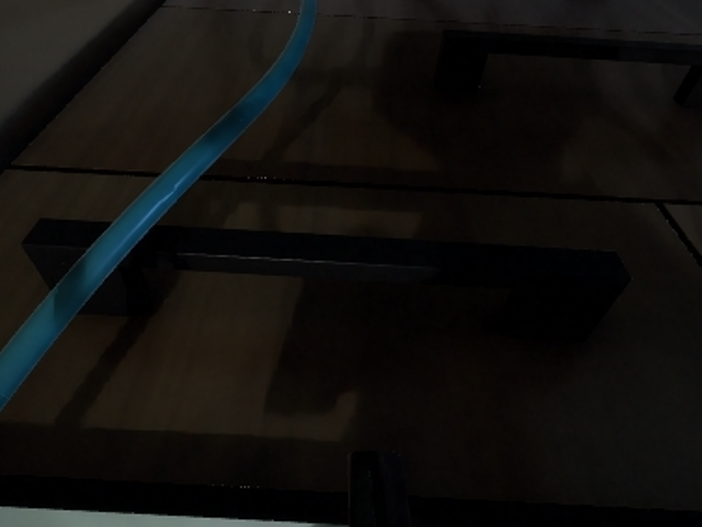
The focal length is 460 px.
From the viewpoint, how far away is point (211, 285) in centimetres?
20.4

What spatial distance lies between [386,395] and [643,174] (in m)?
0.228

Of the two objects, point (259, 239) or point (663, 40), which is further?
point (663, 40)

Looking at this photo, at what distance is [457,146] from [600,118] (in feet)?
0.396

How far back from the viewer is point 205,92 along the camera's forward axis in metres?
0.334

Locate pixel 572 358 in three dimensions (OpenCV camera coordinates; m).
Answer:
(0.089, 0.038, 0.189)

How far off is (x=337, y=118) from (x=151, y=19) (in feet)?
0.822

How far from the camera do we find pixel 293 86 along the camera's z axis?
1.142ft

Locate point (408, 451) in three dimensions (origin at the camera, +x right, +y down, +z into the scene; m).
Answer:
(0.020, 0.064, 0.157)

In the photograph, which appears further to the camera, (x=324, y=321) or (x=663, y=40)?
(x=663, y=40)

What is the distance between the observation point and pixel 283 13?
0.461 m

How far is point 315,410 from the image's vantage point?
0.544 feet

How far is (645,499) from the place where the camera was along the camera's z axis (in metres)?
0.152

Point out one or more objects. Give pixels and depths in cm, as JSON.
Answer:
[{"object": "bendy blue cable", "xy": [189, 162], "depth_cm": 14.2}, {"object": "drawer", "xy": [641, 6], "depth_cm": 53.6}]

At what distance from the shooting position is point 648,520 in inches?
6.18

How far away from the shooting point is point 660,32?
0.477 meters

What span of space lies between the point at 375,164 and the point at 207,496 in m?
0.198

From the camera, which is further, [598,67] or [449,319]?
[598,67]
